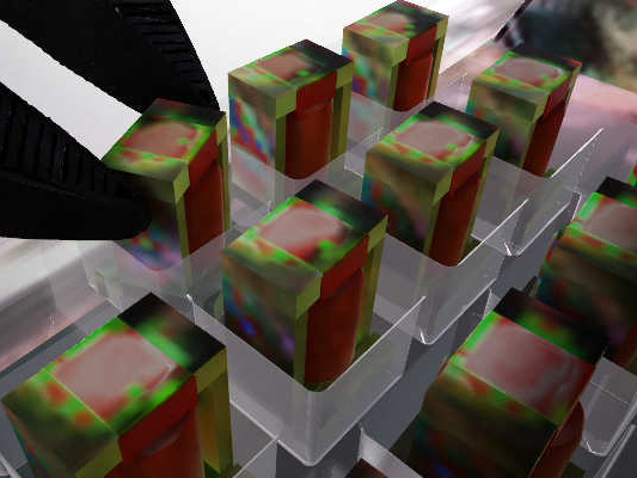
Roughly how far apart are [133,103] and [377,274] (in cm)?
8.4

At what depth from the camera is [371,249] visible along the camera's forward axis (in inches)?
5.82

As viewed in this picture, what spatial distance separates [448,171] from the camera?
16.0 centimetres

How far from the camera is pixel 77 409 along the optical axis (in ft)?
0.351

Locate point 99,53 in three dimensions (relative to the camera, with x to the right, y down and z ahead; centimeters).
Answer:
(-5.9, -5.0, 18.0)

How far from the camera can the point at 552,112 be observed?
0.197 m

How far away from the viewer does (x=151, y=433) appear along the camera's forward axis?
110 millimetres

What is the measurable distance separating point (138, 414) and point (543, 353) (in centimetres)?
7.0

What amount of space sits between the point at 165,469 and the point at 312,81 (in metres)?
0.114

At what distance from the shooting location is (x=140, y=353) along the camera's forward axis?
11.6 centimetres

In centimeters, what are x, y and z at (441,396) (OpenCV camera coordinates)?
(2.0, 2.6, 11.3)

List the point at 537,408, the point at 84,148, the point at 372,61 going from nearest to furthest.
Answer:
the point at 537,408, the point at 84,148, the point at 372,61

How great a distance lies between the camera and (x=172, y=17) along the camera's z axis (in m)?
0.185

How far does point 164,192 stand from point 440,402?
79 millimetres

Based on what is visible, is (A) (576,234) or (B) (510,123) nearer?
(A) (576,234)

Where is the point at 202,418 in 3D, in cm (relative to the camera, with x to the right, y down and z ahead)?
(-2.3, 3.5, 13.2)

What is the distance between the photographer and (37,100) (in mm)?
415

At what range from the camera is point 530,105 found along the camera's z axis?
186 mm

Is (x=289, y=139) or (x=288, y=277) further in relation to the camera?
(x=289, y=139)

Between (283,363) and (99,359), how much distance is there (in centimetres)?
4.2

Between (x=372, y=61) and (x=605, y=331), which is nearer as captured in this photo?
(x=605, y=331)

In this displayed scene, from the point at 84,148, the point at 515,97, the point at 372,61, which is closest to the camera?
the point at 84,148

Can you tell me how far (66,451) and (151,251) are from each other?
0.074 m
